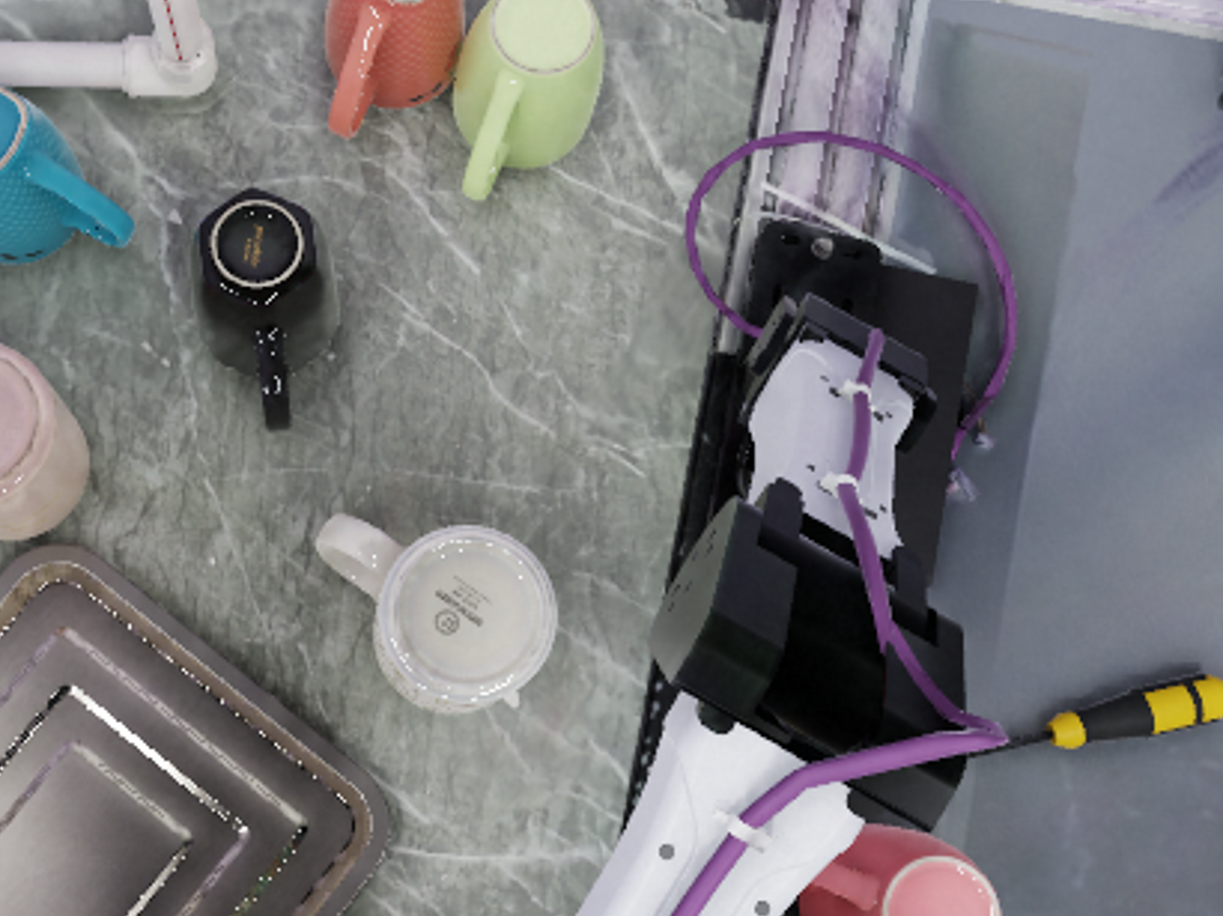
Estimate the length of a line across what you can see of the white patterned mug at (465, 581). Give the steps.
Actual size ≈ 8.9 cm
Edge pixels: (373, 632), (525, 549)
Size in the image = √((525 − 373)² + (632 − 549)²) = 173 px
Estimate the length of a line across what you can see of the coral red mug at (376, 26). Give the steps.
Actual size ≈ 7.9 cm
Edge pixels: (325, 26), (465, 26)
Size in the image = 465 − 325 = 140 px
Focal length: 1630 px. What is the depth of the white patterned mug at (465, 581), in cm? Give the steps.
Distance = focal length × actual size ÷ size in the image = 1630 × 8.9 ÷ 173 = 83.9 cm
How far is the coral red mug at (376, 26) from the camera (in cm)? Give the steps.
Distance = focal length × actual size ÷ size in the image = 1630 × 7.9 ÷ 140 = 92.0 cm
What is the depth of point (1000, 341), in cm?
94.3
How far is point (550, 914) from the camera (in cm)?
88.0
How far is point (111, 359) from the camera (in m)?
0.928
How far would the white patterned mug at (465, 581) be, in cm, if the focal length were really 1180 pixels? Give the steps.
Distance = focal length × actual size ÷ size in the image = 1180 × 8.9 ÷ 173 = 60.7 cm
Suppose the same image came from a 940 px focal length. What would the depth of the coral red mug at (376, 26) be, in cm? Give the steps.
Distance = focal length × actual size ÷ size in the image = 940 × 7.9 ÷ 140 = 53.0 cm
